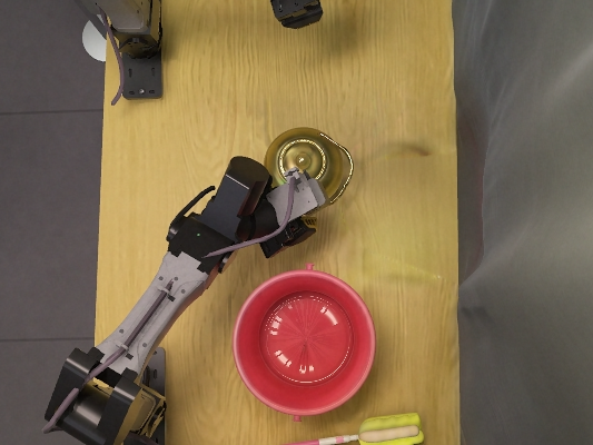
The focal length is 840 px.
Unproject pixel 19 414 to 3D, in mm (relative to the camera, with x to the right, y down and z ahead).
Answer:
(-709, 491, 2133)

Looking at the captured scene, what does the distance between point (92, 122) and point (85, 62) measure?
0.166 m

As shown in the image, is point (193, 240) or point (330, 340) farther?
point (330, 340)

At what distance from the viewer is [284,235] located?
1.195 meters

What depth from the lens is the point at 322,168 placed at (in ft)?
4.363

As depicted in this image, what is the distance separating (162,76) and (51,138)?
34.60 inches

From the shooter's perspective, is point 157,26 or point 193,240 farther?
point 157,26

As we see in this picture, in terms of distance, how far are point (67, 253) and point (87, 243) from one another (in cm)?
5.8

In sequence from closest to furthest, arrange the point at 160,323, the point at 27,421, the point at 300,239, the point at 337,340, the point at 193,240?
1. the point at 160,323
2. the point at 193,240
3. the point at 300,239
4. the point at 337,340
5. the point at 27,421

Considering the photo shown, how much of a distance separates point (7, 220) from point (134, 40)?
1.051m

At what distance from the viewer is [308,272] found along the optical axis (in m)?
1.226

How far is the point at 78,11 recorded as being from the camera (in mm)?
2248

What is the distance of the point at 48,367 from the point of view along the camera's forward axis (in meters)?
2.144

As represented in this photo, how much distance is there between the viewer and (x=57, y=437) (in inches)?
83.58

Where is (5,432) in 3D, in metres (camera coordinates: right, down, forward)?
(-0.745, 0.536, 2.130)

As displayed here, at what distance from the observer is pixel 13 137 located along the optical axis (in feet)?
7.271

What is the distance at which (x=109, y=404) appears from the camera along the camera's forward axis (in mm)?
947
